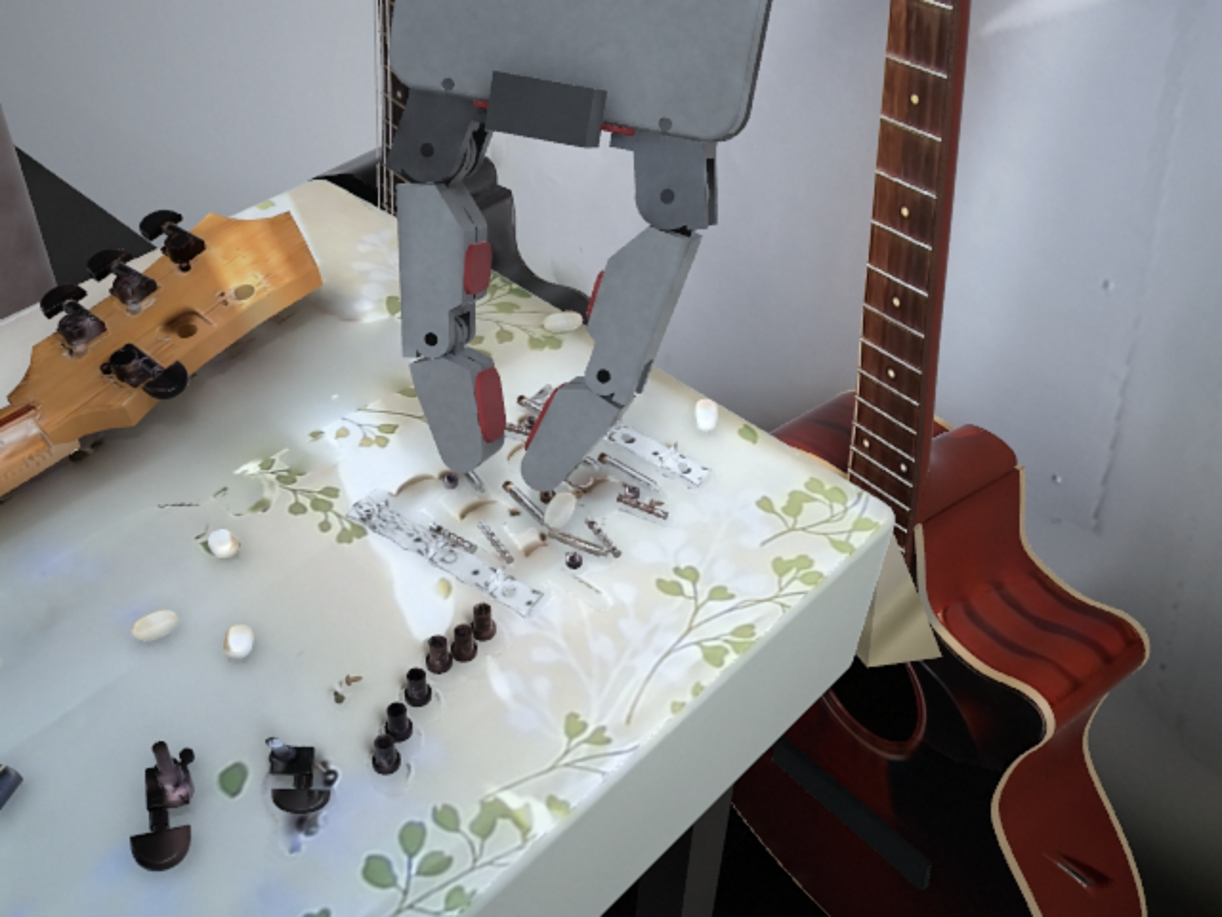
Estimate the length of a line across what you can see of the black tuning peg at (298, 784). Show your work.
Physical size ≈ 2.5 cm
Edges: (295, 747), (302, 813)
Size in pixels = sqrt((302 - 295)^2 + (813 - 747)^2) = 66 px
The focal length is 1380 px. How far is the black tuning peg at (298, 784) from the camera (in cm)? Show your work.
Distance = focal length * physical size / size in pixels = 1380 * 2.5 / 66 = 52.3 cm
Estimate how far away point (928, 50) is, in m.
0.662
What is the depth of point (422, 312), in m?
0.576
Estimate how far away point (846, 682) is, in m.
1.137
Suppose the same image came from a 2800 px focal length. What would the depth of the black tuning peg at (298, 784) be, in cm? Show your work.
Distance = focal length * physical size / size in pixels = 2800 * 2.5 / 66 = 106.1 cm
